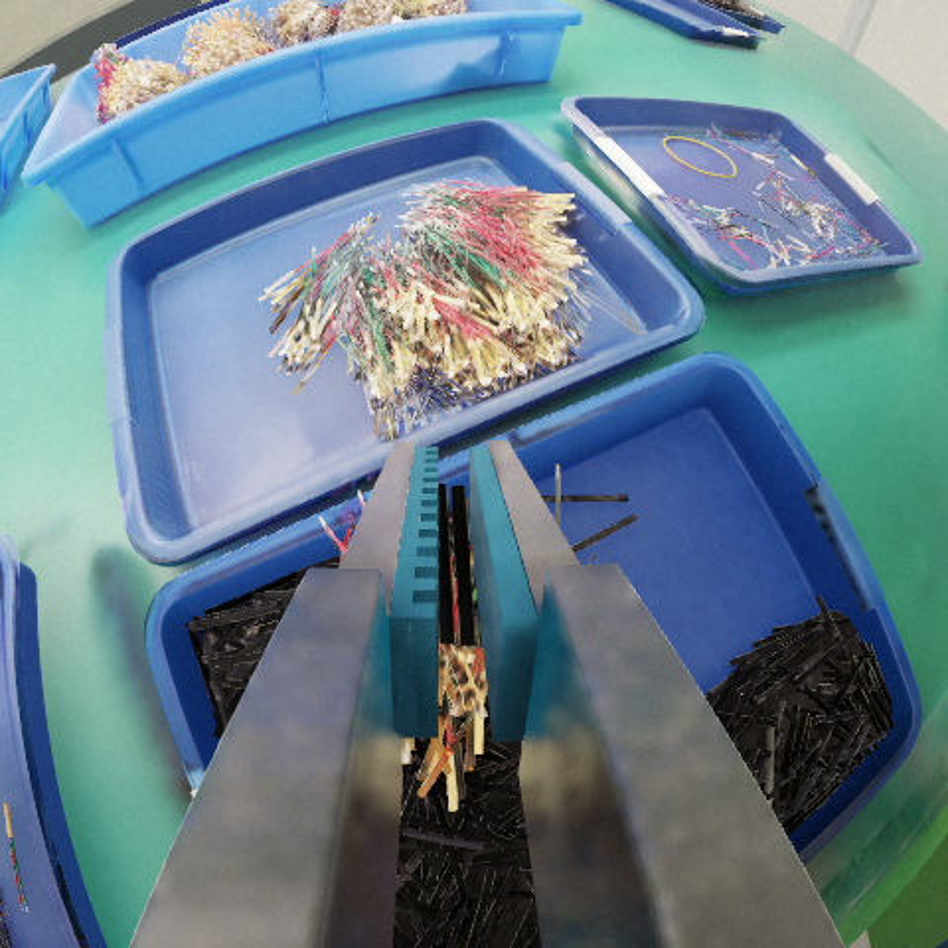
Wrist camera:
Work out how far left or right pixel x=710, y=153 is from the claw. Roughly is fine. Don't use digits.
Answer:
Seven inches to the right
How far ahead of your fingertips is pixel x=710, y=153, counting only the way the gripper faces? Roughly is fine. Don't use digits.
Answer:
Nine inches
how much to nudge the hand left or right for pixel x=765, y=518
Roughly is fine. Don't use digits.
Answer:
Five inches to the right
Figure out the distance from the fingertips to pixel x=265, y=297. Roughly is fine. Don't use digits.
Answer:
Six inches
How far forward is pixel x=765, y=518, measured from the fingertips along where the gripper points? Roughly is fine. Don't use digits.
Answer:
Two inches
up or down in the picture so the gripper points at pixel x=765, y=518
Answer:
Down
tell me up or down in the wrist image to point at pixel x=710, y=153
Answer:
Up
